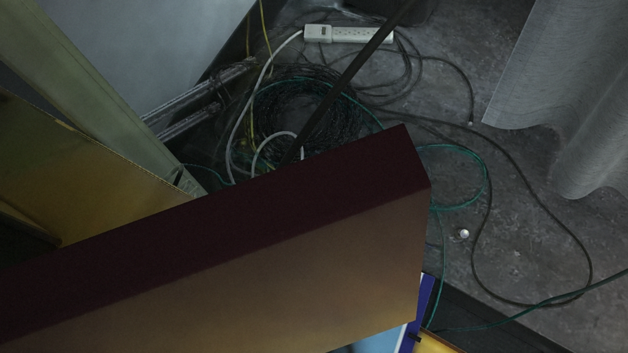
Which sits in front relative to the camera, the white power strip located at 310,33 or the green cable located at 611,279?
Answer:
the green cable
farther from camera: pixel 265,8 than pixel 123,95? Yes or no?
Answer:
yes
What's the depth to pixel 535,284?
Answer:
1.45 m
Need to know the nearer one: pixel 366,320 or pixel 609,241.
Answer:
pixel 366,320
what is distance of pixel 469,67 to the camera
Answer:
1.69 m
